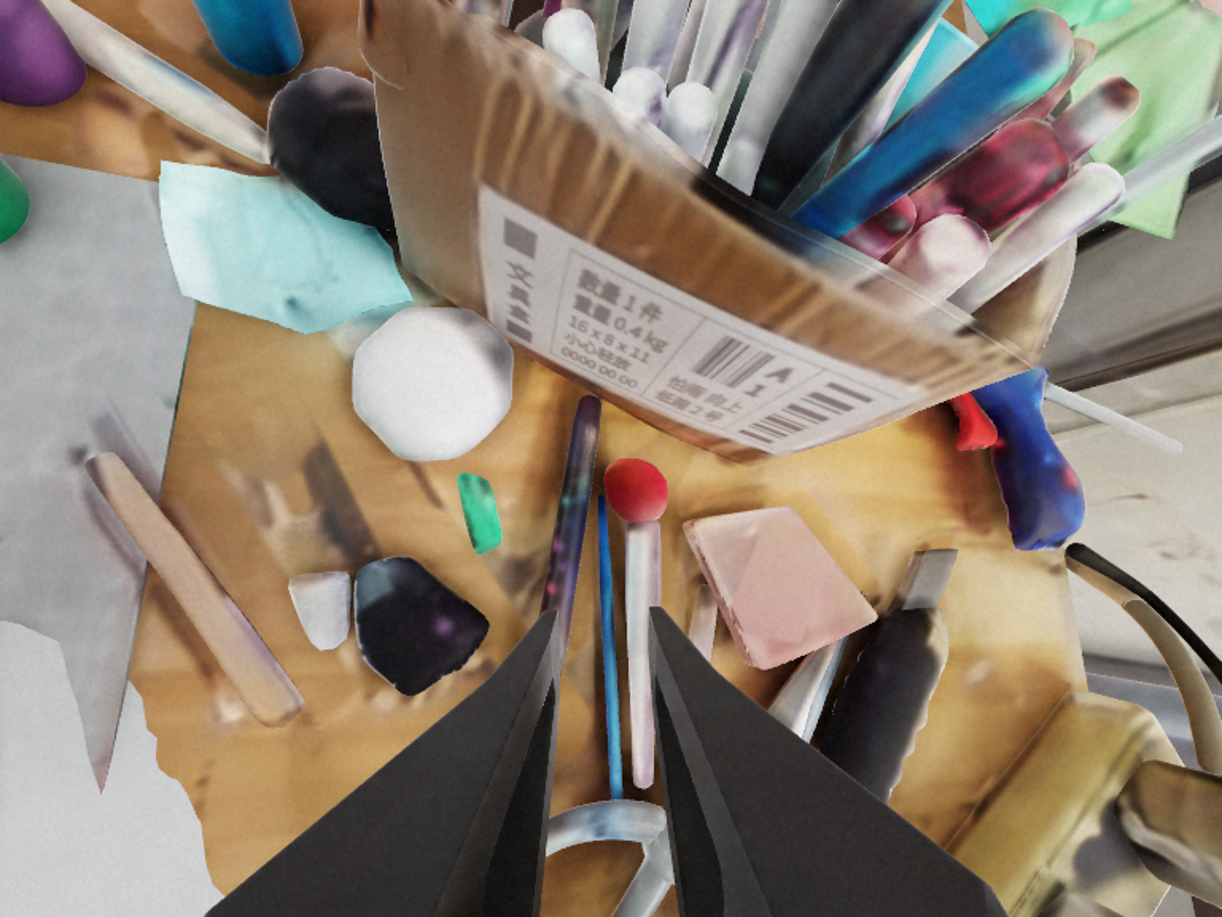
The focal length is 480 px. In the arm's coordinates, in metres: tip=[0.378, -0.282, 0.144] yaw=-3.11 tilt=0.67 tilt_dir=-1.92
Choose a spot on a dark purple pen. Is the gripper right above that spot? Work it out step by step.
Dark purple pen: pixel (557, 564)
Where the gripper would land: (560, 609)
Gap right in the image ≈ -0.001 m
Gap up in the image ≈ 0.015 m
Image right, in the arm's axes = (cos(yaw), sin(yaw)) = (cos(-3.11), sin(-3.11)) = (-1.000, -0.032)
Image up, in the arm's axes = (-sin(yaw), cos(yaw)) = (0.032, -1.000)
Move = gap right · image right + gap up · image up = -0.001 · (-1.000, -0.032) + 0.015 · (0.032, -1.000) = (0.001, -0.015) m
Target = tip + move = (0.378, -0.282) + (0.001, -0.015) = (0.379, -0.297) m
Length of the move = √(0.001² + (-0.015)²) = 0.015 m
Lined up (within 0.02 m)? 0.015 < 0.02, so yes
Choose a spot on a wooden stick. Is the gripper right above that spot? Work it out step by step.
Wooden stick: pixel (186, 580)
Where the gripper would land: (560, 609)
Gap right in the image ≈ -0.113 m
Gap up in the image ≈ 0.014 m
Image right, in the arm's axes = (cos(yaw), sin(yaw)) = (cos(-3.11), sin(-3.11)) = (-1.000, -0.032)
Image up, in the arm's axes = (-sin(yaw), cos(yaw)) = (0.032, -1.000)
Move = gap right · image right + gap up · image up = -0.113 · (-1.000, -0.032) + 0.014 · (0.032, -1.000) = (0.113, -0.010) m
Target = tip + move = (0.378, -0.282) + (0.113, -0.010) = (0.491, -0.292) m
Length of the move = √(0.113² + (-0.010)²) = 0.113 m
Lined up (within 0.02 m)? 0.113 ≥ 0.02, so no
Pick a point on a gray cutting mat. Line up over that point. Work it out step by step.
Gray cutting mat: pixel (66, 295)
Where the gripper would land: (560, 609)
Gap right in the image ≈ -0.157 m
Gap up in the image ≈ 0.103 m
Image right, in the arm's axes = (cos(yaw), sin(yaw)) = (cos(-3.11), sin(-3.11)) = (-1.000, -0.032)
Image up, in the arm's axes = (-sin(yaw), cos(yaw)) = (0.032, -1.000)
Move = gap right · image right + gap up · image up = -0.157 · (-1.000, -0.032) + 0.103 · (0.032, -1.000) = (0.160, -0.098) m
Target = tip + move = (0.378, -0.282) + (0.160, -0.098) = (0.538, -0.380) m
Length of the move = √(0.160² + (-0.098)²) = 0.188 m
Already lined up (within 0.02 m)? 0.188 ≥ 0.02, so no
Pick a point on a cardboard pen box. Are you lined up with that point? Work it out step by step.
Cardboard pen box: pixel (747, 339)
Where the gripper would land: (560, 609)
Gap right in the image ≈ 0.037 m
Gap up in the image ≈ 0.072 m
Image right, in the arm's axes = (cos(yaw), sin(yaw)) = (cos(-3.11), sin(-3.11)) = (-1.000, -0.032)
Image up, in the arm's axes = (-sin(yaw), cos(yaw)) = (0.032, -1.000)
Move = gap right · image right + gap up · image up = 0.037 · (-1.000, -0.032) + 0.072 · (0.032, -1.000) = (-0.035, -0.073) m
Target = tip + move = (0.378, -0.282) + (-0.035, -0.073) = (0.343, -0.355) m
Length of the move = √((-0.035)² + (-0.073)²) = 0.081 m
Lined up (within 0.02 m)? 0.081 ≥ 0.02, so no
